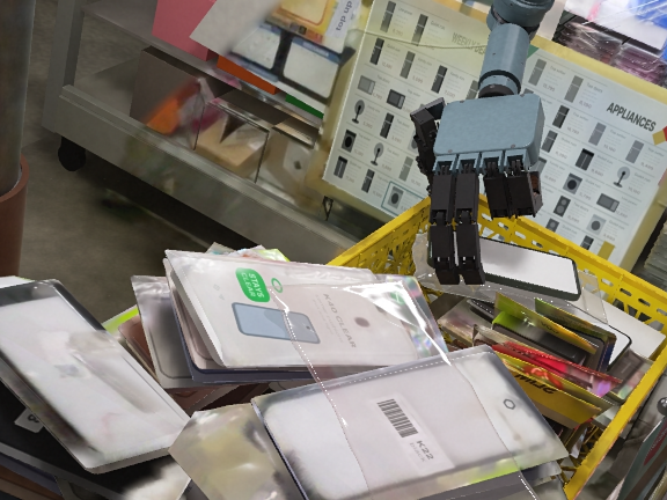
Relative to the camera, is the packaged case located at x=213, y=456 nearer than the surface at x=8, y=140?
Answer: yep
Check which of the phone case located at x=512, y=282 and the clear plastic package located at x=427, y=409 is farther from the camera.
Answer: the phone case
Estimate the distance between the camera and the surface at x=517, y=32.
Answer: ~49.1in
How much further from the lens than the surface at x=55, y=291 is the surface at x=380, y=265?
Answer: ~20.7in
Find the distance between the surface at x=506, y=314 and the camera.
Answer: ~40.7in
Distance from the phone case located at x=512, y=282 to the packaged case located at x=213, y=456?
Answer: ~25.3in
